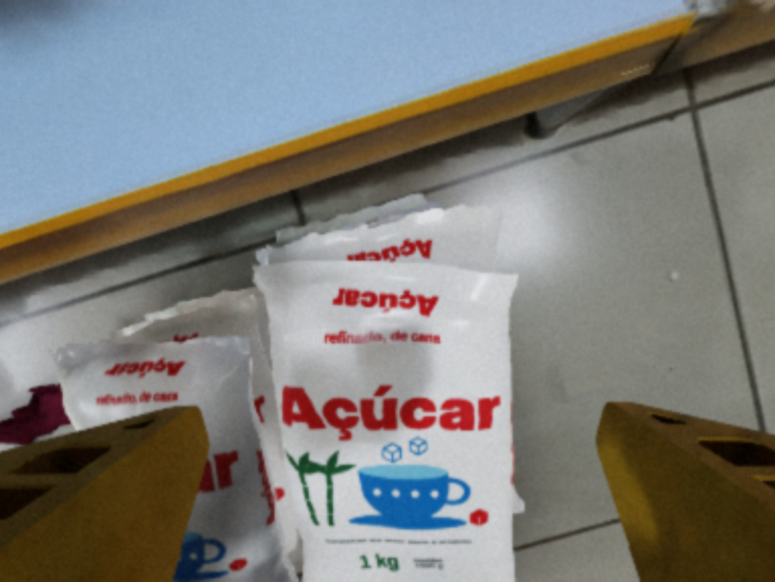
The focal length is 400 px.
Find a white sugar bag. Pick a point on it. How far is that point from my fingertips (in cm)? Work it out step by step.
Where the fingertips would meet: pixel (402, 417), depth ≈ 9.4 cm
White sugar bag: pixel (436, 490), depth ≈ 23.9 cm
Forward = object depth - fingertip depth = 23.9 - 9.4 = 14.5 cm
Right of the fingertips ≈ 2.5 cm
Down from the fingertips ≈ 8.9 cm
Total distance = √(forward² + right² + down²) = √(14.5² + 2.5² + 8.9²) = 17.2 cm
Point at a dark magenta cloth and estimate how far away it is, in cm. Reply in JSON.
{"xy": [53, 415], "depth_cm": 44.9}
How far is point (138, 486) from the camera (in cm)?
6.9
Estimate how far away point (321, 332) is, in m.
0.215
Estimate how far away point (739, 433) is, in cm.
7.2
